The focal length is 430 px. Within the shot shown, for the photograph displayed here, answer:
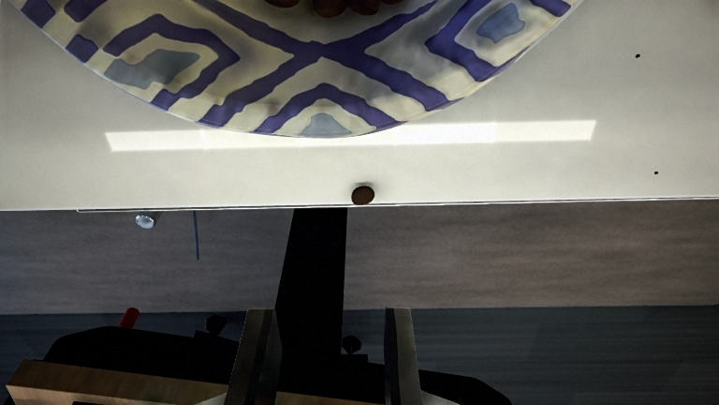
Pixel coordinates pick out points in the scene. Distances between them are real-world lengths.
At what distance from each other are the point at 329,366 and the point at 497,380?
153.4cm

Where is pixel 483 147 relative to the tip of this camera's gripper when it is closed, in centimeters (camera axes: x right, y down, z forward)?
(5.4, -5.7, 3.4)

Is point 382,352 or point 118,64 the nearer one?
point 118,64

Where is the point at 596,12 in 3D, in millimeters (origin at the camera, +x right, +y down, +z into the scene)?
(72, -58, 132)

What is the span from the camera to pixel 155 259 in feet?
4.66

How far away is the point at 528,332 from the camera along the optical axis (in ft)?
5.39

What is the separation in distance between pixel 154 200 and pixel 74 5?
9.2cm

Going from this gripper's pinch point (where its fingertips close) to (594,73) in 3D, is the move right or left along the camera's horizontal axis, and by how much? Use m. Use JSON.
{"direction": "right", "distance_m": 0.086}

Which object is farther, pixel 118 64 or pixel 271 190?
pixel 271 190

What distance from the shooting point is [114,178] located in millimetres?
172

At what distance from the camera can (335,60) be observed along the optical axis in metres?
0.12

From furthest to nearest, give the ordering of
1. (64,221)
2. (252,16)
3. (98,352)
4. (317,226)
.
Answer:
1. (64,221)
2. (317,226)
3. (98,352)
4. (252,16)

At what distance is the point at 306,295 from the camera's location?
2.136 ft

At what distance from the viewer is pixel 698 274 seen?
4.715 feet

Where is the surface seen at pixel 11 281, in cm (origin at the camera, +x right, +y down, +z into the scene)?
(-120.1, 27.3, 149.4)

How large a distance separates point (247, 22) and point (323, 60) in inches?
0.98

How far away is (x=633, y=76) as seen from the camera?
0.472 feet

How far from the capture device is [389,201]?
177 mm

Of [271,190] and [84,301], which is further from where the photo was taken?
[84,301]

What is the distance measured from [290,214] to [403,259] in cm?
39.5

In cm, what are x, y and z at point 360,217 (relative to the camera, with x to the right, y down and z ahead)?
(0.4, 4.4, 130.0)

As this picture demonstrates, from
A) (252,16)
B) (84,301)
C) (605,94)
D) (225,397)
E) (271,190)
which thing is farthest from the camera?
(84,301)

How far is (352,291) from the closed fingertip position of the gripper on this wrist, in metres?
1.41

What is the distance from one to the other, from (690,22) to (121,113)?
7.46 inches

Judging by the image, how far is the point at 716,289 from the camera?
1482 millimetres

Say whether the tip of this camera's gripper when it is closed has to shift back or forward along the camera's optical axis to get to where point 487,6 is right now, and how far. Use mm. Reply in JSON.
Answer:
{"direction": "back", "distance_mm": 24}
